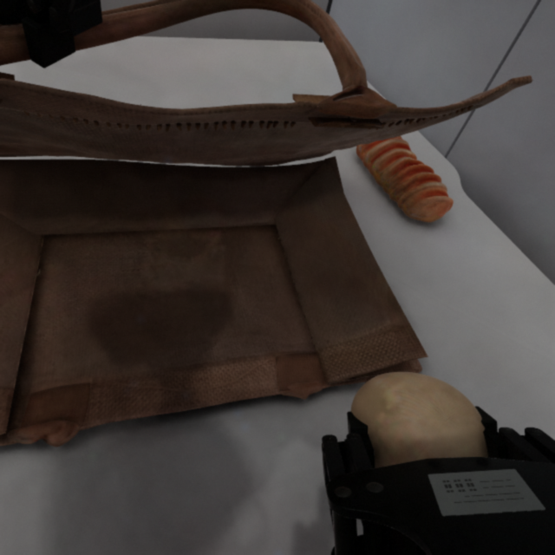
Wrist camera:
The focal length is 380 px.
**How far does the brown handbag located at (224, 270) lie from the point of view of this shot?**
Roughly 0.336 m.

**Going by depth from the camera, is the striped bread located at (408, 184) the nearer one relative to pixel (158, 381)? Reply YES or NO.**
NO

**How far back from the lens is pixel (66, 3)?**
Its depth is about 0.139 m.

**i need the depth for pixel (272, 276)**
It's roughly 0.342 m from the lens.

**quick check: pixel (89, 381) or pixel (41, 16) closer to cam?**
Pixel (41, 16) sits closer.

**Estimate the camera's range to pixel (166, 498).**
Depth: 0.229 m.

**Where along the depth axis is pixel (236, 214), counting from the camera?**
Somewhere near 0.376 m.

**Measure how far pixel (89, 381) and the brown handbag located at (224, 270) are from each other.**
About 0.136 m, straight-line.

